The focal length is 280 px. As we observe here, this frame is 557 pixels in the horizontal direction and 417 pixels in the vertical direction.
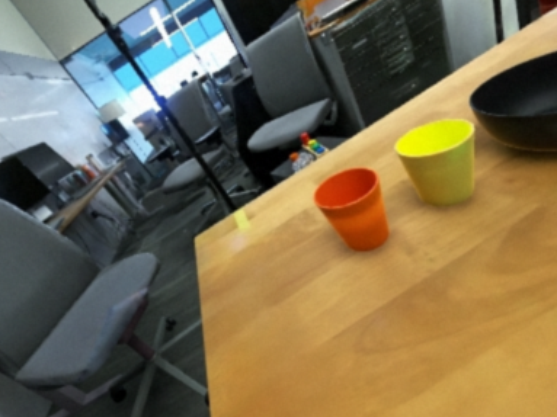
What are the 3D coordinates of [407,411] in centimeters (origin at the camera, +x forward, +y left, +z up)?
(22.0, -9.1, -15.0)

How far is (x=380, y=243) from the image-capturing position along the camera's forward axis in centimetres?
34.8

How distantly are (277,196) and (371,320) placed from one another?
333 mm

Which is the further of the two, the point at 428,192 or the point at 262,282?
the point at 262,282

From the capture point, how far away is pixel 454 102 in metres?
0.550

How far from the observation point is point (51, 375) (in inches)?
30.45

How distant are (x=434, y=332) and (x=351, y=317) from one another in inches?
2.84

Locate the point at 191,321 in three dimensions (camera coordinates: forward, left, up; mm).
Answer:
(1533, 516, -642)

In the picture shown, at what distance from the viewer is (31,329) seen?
95.8cm

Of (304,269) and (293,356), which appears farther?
(304,269)

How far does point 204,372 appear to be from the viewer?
1.237 metres

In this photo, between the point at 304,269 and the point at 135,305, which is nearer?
the point at 304,269

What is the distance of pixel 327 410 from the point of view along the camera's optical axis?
241 millimetres

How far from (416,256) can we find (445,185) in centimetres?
8.8

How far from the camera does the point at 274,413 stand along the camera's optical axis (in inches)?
10.04

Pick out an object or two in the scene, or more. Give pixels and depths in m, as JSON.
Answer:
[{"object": "orange cup", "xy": [349, 212], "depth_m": 0.311}, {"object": "yellow cup", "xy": [442, 182], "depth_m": 0.331}]

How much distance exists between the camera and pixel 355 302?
12.13 inches

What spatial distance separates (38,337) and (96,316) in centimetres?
31.5
